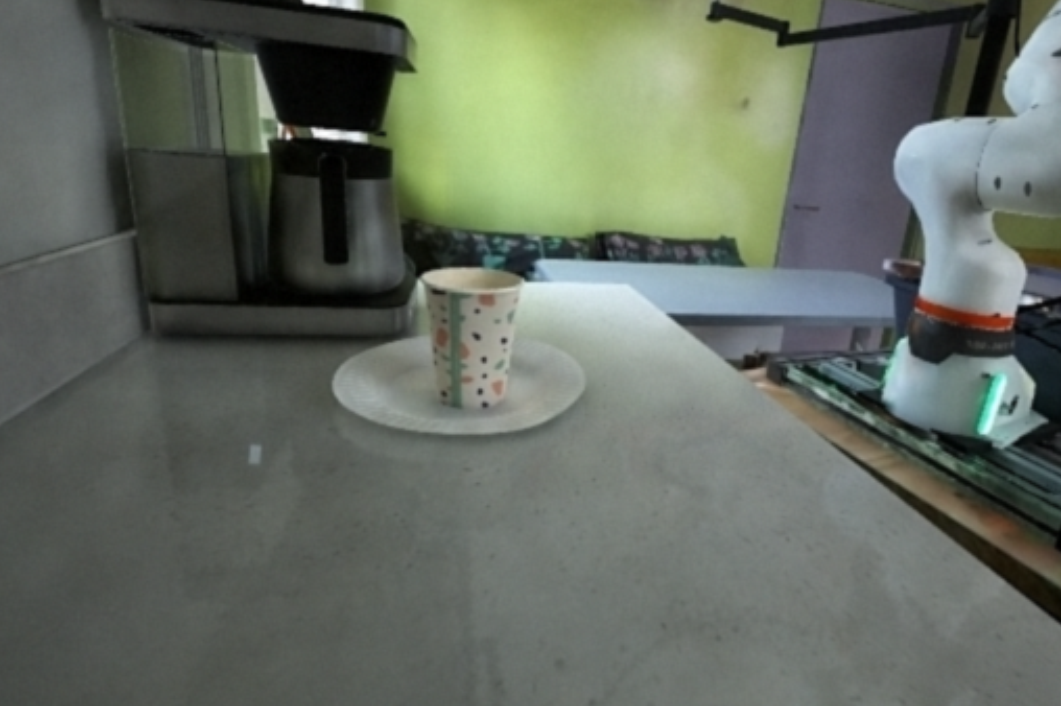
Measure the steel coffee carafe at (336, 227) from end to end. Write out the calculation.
True size ≈ 17.6 cm
Edge pixels: (336, 139), (336, 296)
Size in pixels = 296 - 139 = 157 px
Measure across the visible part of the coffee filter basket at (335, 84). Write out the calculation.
True size ≈ 8.3 cm
Edge pixels: (316, 129), (325, 48)
Size in pixels = sqrt((325 - 316)^2 + (129 - 48)^2) = 81 px
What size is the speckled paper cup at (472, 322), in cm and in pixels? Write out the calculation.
True size ≈ 13.2 cm
Edge pixels: (472, 267), (472, 409)
Size in pixels = 409 - 267 = 142 px
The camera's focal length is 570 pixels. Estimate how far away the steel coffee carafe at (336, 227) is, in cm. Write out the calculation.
Depth = focal length * true size / size in pixels = 570 * 17.6 / 157 = 63.9 cm
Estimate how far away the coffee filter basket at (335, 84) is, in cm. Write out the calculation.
Depth = focal length * true size / size in pixels = 570 * 8.3 / 81 = 58.4 cm
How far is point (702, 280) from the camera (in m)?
2.025
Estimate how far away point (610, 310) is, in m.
0.864
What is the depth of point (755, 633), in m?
0.287
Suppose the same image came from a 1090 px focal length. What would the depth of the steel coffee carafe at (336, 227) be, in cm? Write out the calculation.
Depth = focal length * true size / size in pixels = 1090 * 17.6 / 157 = 122.2 cm
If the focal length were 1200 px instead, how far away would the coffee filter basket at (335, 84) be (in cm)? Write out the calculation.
Depth = focal length * true size / size in pixels = 1200 * 8.3 / 81 = 123.0 cm
